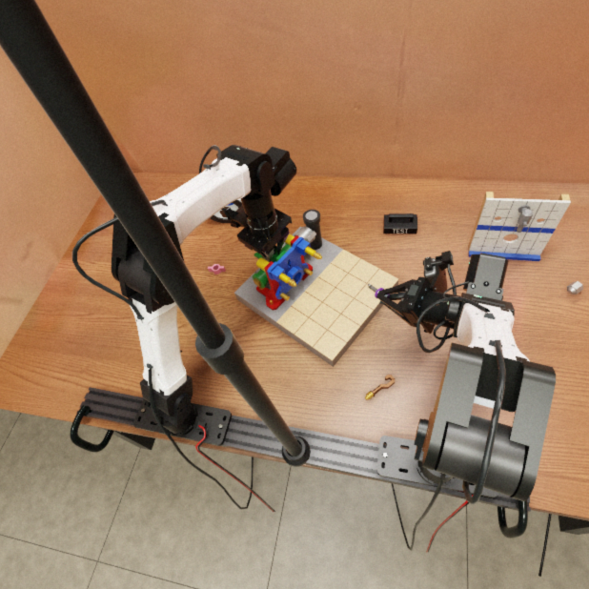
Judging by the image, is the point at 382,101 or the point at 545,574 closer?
the point at 382,101

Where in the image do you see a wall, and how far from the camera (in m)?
[521,214], 0.833 m

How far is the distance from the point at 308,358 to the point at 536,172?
0.771 meters

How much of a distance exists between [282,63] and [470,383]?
86.5cm

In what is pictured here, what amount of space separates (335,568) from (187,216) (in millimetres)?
1249

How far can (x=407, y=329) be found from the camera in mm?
912

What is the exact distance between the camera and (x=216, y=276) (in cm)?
106.9

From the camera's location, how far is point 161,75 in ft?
3.415

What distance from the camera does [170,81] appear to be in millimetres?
1050

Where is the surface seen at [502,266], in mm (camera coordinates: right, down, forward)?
(316, -43, 622)

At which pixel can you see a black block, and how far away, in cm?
(399, 227), 104.2 cm

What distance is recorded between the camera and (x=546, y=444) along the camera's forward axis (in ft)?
2.456

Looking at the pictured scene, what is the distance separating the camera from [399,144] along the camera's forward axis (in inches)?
42.35

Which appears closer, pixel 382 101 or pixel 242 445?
pixel 242 445

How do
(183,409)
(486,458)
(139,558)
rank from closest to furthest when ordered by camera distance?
(486,458) < (183,409) < (139,558)

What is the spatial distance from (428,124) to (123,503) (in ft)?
5.247

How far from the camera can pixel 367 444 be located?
770 mm

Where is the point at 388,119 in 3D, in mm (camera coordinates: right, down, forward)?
(234, -435, 1022)

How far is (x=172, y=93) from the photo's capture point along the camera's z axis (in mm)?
1079
